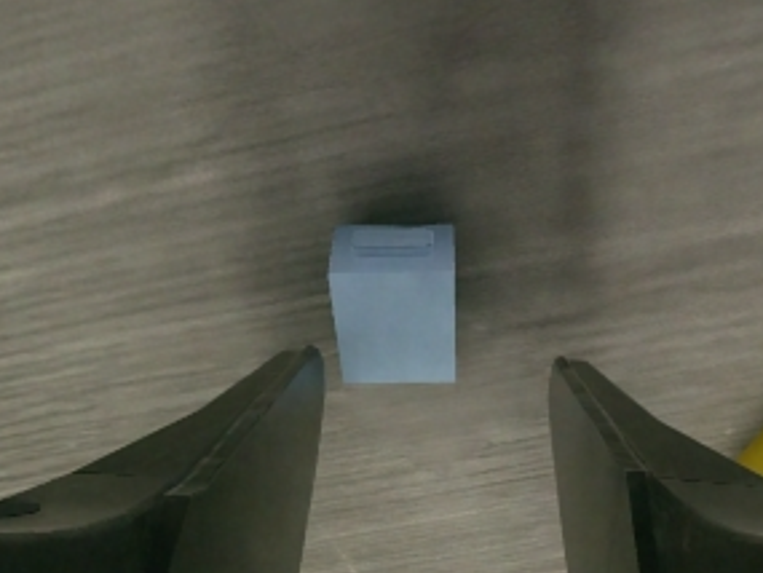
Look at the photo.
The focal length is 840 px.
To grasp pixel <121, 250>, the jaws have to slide left.
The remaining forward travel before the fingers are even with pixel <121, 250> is 1.5 centimetres.
